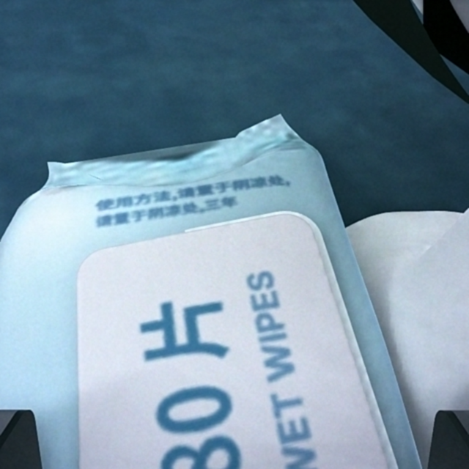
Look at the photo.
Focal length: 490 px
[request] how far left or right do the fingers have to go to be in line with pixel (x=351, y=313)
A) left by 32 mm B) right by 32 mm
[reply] B
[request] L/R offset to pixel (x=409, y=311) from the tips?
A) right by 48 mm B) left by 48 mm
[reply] A
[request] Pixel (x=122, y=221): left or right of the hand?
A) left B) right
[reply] A
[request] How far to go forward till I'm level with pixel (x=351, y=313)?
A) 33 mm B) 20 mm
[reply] A
